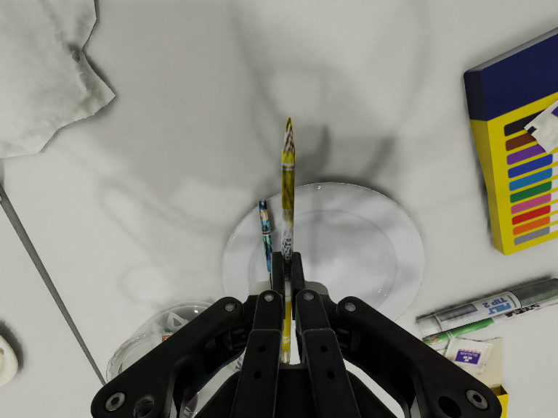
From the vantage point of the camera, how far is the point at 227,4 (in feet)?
0.52

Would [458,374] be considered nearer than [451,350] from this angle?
Yes

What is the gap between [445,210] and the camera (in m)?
0.21

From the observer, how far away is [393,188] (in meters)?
0.21

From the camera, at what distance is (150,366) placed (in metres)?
0.09

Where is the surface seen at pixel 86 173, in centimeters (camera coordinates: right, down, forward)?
(-15.9, -3.0, 20.2)

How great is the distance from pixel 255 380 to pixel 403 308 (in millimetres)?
219

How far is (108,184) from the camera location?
0.675ft

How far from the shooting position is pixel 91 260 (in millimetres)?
236

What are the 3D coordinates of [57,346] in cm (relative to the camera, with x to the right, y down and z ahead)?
(-25.7, 15.9, 28.3)

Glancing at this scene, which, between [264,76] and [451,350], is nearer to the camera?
[264,76]

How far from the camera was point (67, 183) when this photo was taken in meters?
0.21

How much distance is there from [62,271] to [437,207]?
358 mm

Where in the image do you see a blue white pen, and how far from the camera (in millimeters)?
(267, 242), 205 millimeters

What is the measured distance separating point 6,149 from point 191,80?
0.16 metres

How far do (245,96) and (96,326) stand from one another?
0.958 feet

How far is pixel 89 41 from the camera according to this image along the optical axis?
6.53 inches

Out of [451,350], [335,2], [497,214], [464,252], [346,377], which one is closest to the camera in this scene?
[346,377]
